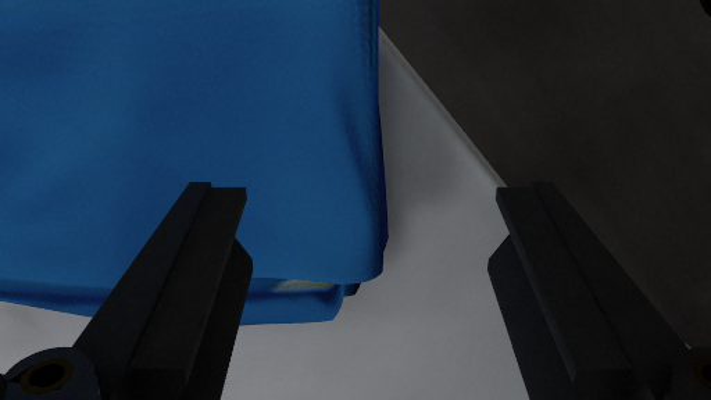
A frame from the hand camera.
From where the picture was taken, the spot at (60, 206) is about 10 in away.
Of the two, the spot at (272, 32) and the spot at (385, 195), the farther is the spot at (385, 195).
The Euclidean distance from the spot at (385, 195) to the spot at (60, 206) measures 5 in.
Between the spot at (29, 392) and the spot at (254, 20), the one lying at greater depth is the spot at (254, 20).
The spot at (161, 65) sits 9 in from the camera.
